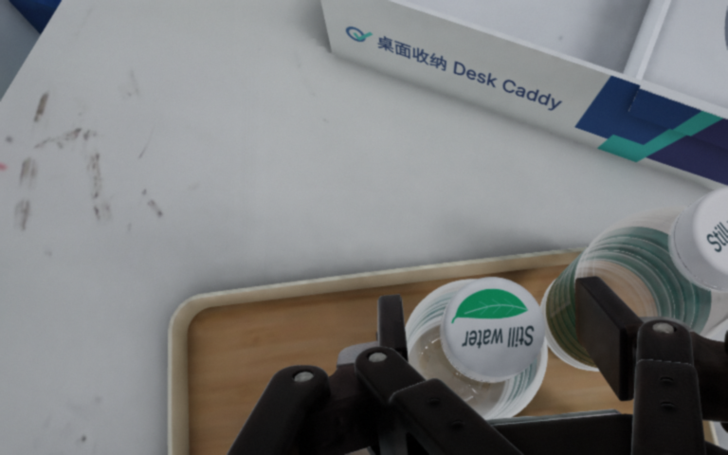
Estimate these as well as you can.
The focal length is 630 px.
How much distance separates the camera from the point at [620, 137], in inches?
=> 15.4 in
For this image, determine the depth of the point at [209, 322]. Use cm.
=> 39.3 cm
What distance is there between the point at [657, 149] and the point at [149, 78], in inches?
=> 13.7 in
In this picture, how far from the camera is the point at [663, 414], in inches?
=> 4.6 in
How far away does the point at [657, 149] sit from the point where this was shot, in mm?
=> 386 mm
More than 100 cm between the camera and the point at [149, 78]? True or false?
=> false
